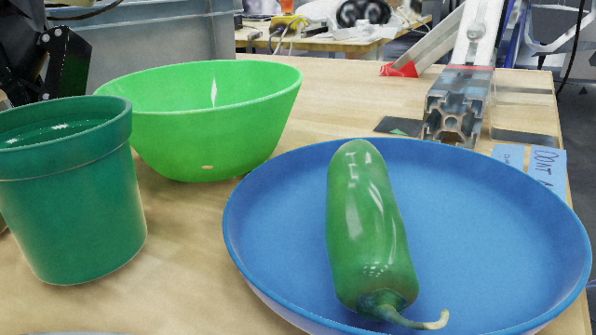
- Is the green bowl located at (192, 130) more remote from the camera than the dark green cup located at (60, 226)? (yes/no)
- yes
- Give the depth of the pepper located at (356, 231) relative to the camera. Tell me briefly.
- Maybe 160 millimetres.
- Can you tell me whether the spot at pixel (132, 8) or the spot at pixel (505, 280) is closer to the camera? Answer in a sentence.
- The spot at pixel (505, 280) is nearer.
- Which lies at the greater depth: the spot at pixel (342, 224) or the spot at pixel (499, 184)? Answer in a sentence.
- My answer is the spot at pixel (499, 184).
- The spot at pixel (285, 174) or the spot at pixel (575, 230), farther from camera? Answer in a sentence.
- The spot at pixel (285, 174), it's more distant.
